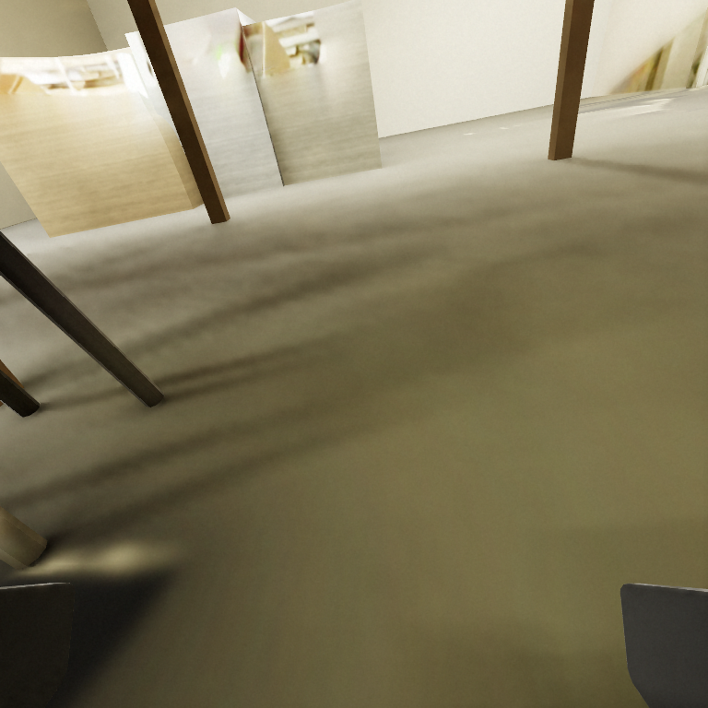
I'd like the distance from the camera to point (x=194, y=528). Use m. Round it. That's 0.27m.
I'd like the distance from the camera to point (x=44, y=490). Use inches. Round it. Depth: 13in.
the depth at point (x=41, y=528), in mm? I'd say 300mm.
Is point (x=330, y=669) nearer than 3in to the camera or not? No.
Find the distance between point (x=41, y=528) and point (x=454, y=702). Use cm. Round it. Approximately 34cm.
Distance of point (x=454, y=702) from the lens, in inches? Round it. The camera is 7in from point (x=454, y=702).
